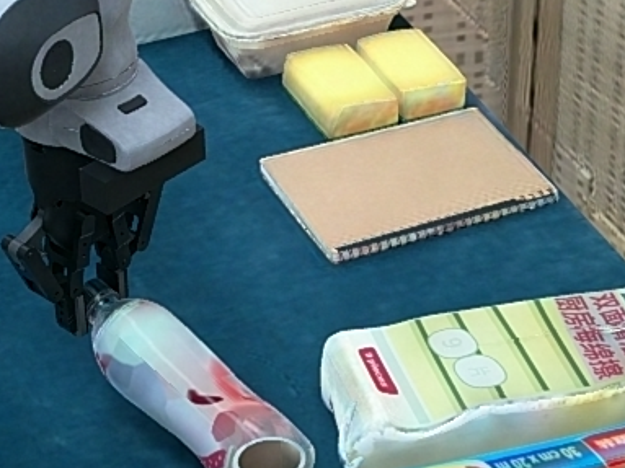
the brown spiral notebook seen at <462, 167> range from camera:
1.85m
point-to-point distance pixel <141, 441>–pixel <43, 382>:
0.10m
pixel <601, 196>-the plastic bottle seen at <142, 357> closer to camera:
The plastic bottle seen at <142, 357>
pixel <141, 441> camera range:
1.58m
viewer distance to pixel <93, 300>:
1.56m
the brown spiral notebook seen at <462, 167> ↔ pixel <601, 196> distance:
0.64m
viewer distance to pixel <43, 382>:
1.64m
